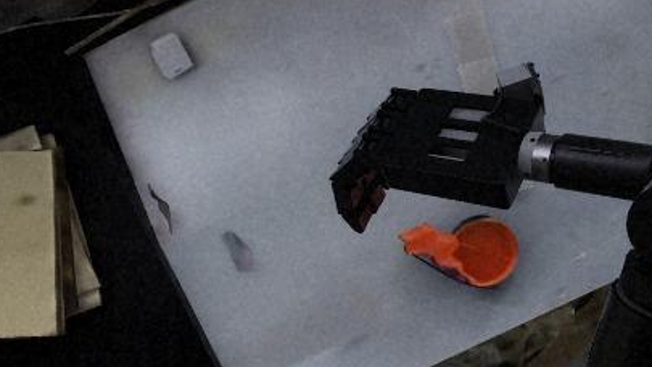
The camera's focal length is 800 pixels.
[request] Estimate how far from the lens the white charger block at pixel (169, 44) is.
[reply] 113.7 cm.
[request] Estimate how far from the lens the orange tape dispenser at pixel (485, 259) is.
[reply] 104.0 cm.
[request] Estimate how far from the lens the surface at (491, 185) is.
[reply] 71.7 cm.
[request] Estimate how far from the lens the surface at (636, 229) is.
[reply] 58.3 cm.
[request] Estimate how far from the lens the surface at (129, 330) is.
[reply] 108.9 cm.
[request] Estimate how far from the lens the surface at (12, 353) is.
[reply] 111.4 cm.
